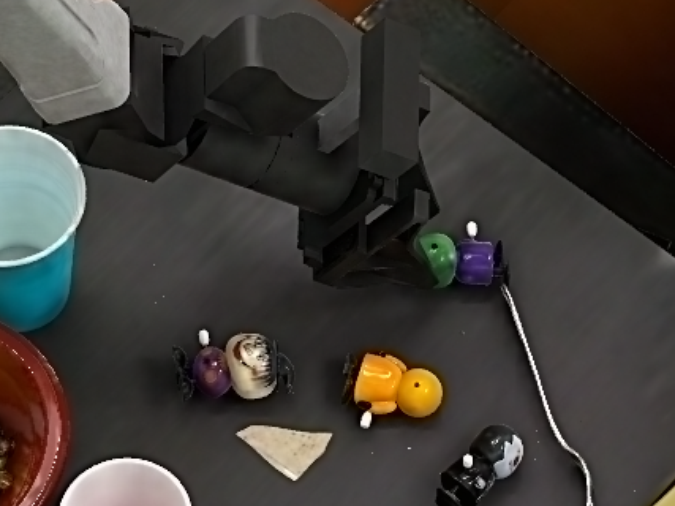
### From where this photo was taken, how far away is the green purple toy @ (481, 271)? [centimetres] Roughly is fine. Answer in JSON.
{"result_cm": 249}

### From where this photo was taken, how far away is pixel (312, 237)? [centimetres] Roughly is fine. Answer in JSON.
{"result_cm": 242}

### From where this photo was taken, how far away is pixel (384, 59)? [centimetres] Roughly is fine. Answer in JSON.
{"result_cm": 234}

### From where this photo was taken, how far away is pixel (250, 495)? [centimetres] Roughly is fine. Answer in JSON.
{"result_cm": 243}

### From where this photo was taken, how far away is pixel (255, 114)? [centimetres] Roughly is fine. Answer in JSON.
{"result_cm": 232}

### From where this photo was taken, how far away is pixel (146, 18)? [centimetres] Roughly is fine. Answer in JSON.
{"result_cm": 260}

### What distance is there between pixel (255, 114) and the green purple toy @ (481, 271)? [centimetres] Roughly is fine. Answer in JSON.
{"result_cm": 23}

